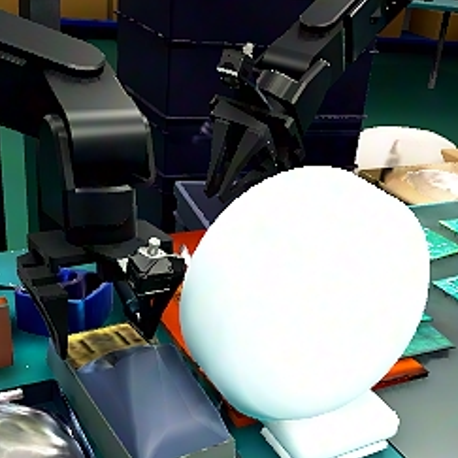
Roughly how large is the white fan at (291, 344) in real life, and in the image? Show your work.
True size ≈ 23.0 cm
Edges: (269, 444), (332, 168)
Apparent size = √((332 - 269)² + (444 - 168)²) = 283 px
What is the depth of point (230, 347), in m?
0.469
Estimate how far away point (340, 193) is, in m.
0.474
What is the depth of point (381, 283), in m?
0.513
